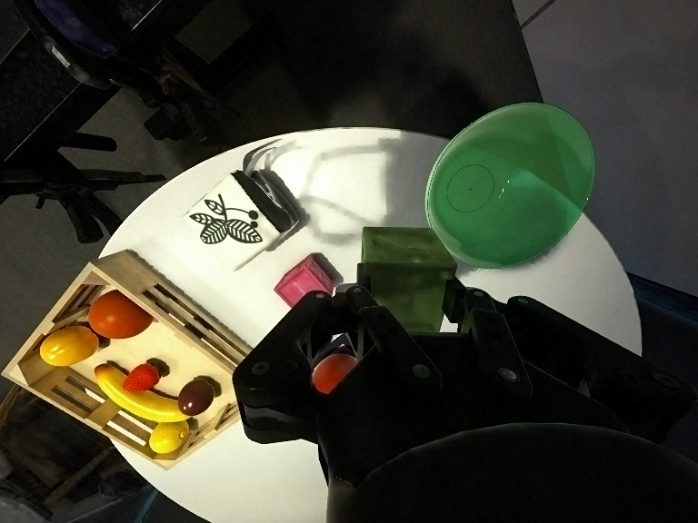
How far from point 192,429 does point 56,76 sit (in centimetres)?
56.6

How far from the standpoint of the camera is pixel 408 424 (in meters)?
0.06

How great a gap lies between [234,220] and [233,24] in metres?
1.03

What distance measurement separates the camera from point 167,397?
1.445 ft

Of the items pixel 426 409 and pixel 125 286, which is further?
pixel 125 286

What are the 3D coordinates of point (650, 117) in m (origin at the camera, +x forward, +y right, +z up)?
(0.625, 0.785, 0.375)

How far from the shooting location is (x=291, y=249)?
0.34m

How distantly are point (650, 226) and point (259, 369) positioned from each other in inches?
48.58

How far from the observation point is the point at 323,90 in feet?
2.96

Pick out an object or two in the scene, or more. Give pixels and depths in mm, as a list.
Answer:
- yellow lemon (177, 432): 423 mm
- yellow fruit (66, 349): 348 mm
- patterned cube (243, 228): 249 mm
- orange fruit (108, 310): 305 mm
- dark plum (197, 400): 387 mm
- green bowl (533, 163): 266 mm

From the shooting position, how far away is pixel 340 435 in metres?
0.06

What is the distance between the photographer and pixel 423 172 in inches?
11.86

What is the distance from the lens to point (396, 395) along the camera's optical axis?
0.07 metres

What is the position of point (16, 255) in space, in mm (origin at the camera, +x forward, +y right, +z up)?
(1160, -1606, 29)

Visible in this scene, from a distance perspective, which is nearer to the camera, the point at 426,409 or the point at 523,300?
the point at 426,409

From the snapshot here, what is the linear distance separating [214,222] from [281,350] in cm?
21.5

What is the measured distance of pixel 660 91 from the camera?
580 millimetres

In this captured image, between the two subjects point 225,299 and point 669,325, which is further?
point 669,325
